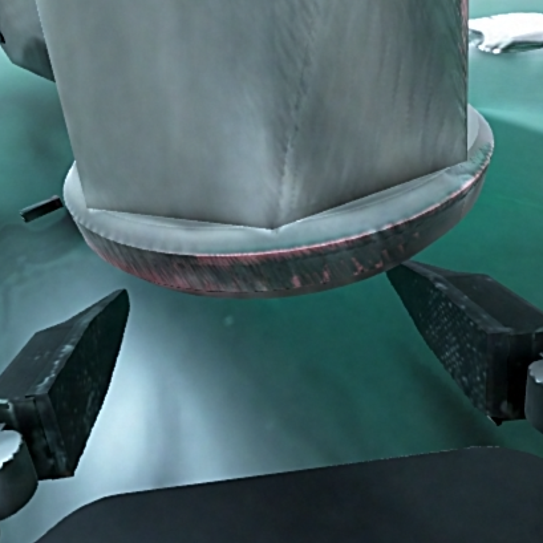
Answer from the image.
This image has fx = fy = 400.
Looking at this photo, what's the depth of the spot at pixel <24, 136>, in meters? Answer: The spot at pixel <24, 136> has a depth from the camera of 0.328 m.
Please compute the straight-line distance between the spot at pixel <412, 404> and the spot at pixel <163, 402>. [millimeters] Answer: The Euclidean distance from the spot at pixel <412, 404> to the spot at pixel <163, 402> measures 86 mm.
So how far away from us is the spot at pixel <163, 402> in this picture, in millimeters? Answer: The spot at pixel <163, 402> is at a depth of 148 mm.
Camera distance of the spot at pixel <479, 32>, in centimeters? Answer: The camera is separated from the spot at pixel <479, 32> by 42.8 cm.
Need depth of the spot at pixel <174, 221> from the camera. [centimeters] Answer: Looking through the camera, the spot at pixel <174, 221> is about 10.7 cm away.
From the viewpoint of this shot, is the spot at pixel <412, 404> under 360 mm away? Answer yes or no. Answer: Yes.
